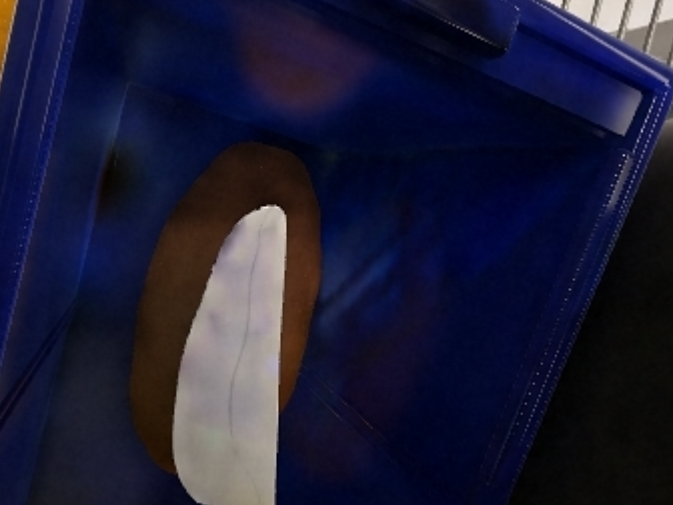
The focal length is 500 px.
The distance from point <383, 469> to the yellow handled white utensil at <229, 363> is 75 millimeters.
The z-distance from the camera to the yellow handled white utensil at <229, 363> is 116 millimeters.
Along the camera's viewing axis, point <601, 307> is 131 millimeters out.
Along the camera's viewing axis, point <205, 371> is 116 millimeters out.
Point <383, 469> lies at roughly 163 millimeters from the camera.
